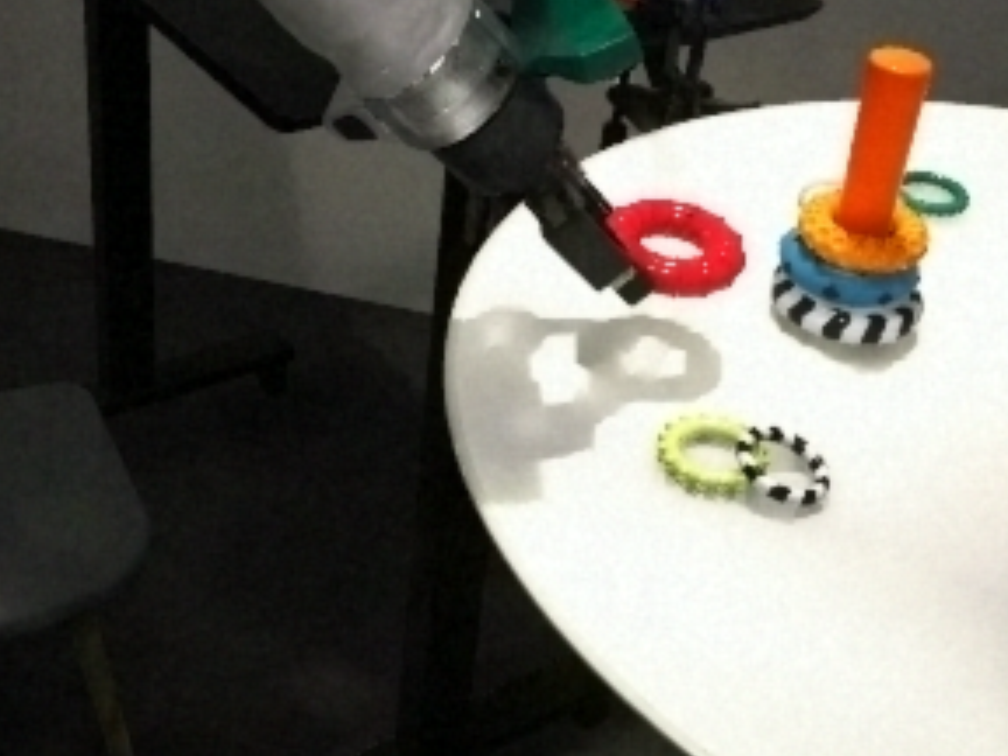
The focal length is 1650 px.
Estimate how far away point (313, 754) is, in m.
2.136
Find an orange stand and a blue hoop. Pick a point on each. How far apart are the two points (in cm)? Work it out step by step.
Orange stand: at (869, 159), depth: about 106.8 cm
Blue hoop: at (845, 288), depth: about 108.7 cm
Gap in the image plane: about 8.5 cm
Depth gap = 108.7 - 106.8 = 1.9 cm
Distance = sqrt(gap in the image plane^2 + depth gap^2) = sqrt(8.5^2 + 1.9^2) = 8.7 cm
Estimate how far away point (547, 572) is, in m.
0.890
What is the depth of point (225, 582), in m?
2.386
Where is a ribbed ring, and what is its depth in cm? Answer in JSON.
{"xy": [719, 232], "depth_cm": 105.7}
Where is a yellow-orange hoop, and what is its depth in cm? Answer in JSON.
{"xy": [817, 236], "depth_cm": 109.2}
